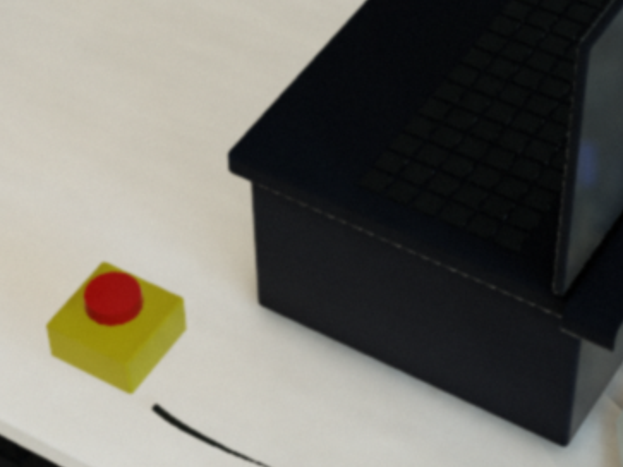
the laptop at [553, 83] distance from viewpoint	1.30m.
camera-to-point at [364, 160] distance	1.26m.
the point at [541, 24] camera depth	1.34m.
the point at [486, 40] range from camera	1.33m.
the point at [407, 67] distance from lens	1.31m.
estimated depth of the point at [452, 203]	1.23m.
